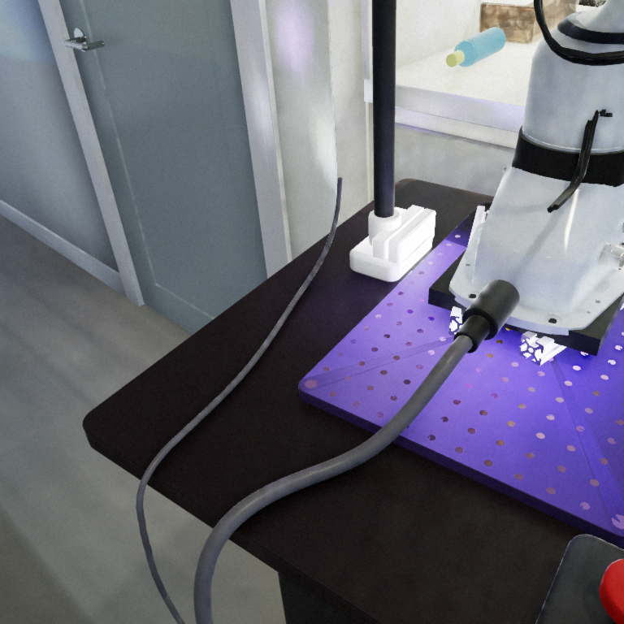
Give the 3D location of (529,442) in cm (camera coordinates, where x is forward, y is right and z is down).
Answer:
(51.3, 18.3, 11.0)

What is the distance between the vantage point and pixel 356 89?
3.730 ft

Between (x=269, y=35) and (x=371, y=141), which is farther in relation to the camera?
(x=371, y=141)

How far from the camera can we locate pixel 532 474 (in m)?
0.487

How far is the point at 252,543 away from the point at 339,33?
88.4cm

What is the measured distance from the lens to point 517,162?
61.3 cm

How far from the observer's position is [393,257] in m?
0.728

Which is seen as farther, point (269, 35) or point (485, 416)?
point (269, 35)

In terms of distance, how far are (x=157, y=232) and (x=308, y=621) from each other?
1.347 meters

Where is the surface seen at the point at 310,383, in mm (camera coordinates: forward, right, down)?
(588, -1, 68)

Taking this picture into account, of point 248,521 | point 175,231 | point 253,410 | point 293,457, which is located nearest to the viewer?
point 248,521

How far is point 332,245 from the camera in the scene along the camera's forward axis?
0.822 metres

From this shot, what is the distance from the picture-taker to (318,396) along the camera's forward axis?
572 millimetres

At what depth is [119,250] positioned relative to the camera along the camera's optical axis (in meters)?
2.104

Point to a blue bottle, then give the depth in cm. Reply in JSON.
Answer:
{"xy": [462, 54], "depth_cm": 110.7}

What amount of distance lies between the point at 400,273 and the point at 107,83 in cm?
129.9

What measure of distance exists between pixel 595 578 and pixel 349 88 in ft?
3.102

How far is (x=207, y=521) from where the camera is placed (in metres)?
0.505
